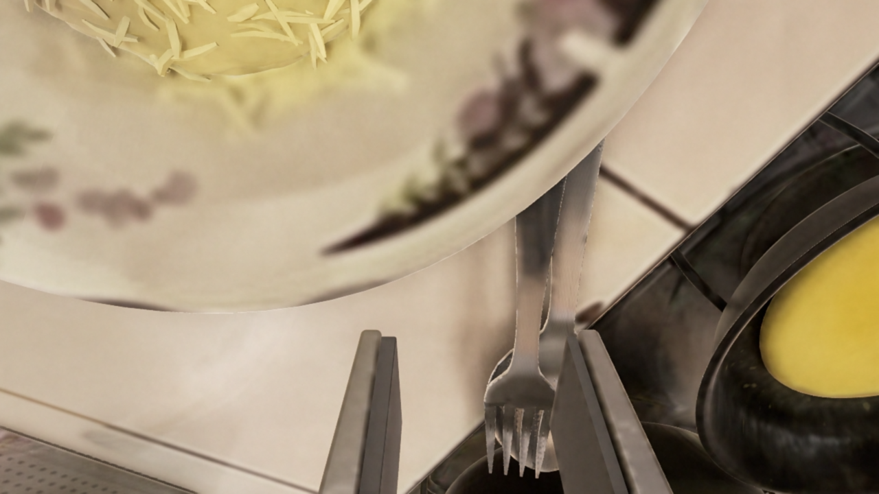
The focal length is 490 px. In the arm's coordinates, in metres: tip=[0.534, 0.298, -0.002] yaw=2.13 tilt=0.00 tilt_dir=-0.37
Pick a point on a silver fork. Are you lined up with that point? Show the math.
Silver fork: at (531, 227)
Spot straight below the gripper: (465, 239)
Gap right in the picture ≈ 0.017 m
Gap up in the picture ≈ 0.015 m
Picture right, in the arm's axes = (cos(yaw), sin(yaw)) = (cos(2.13), sin(2.13)) = (-0.531, 0.848)
Picture up, in the arm's axes = (-sin(yaw), cos(yaw)) = (-0.848, -0.531)
Move = gap right × picture right + gap up × picture up = 0.017 × (-0.531, 0.848) + 0.015 × (-0.848, -0.531) = (-0.022, 0.006) m
New position = tip + move = (0.534, 0.298) + (-0.022, 0.006) = (0.512, 0.304) m
Distance to move = √((-0.022)² + 0.006²) = 0.023 m
Lined up (within 0.02 m)? 0.023 ≥ 0.02, so no
